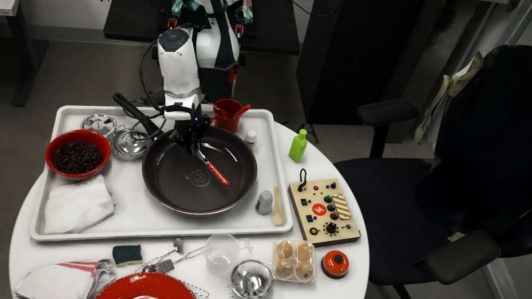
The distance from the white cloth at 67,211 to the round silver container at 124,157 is 22.1 cm.
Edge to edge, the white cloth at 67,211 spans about 16.7 cm.
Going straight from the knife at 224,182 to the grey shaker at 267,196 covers 12.0 cm.
